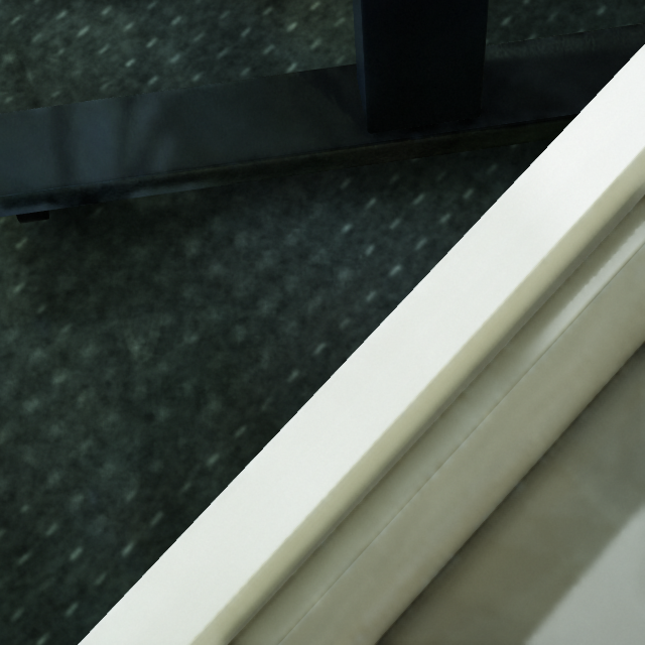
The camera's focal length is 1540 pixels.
| pixel [6, 327] camera range (inches) | 43 |
| pixel [253, 600] vs pixel [282, 220] nearer | pixel [253, 600] |
| camera range to pixel [115, 315] (inches) | 43 |
| pixel [129, 118] observed depth (inches) | 43 |
| measured depth of pixel [76, 320] (inches) | 43 |
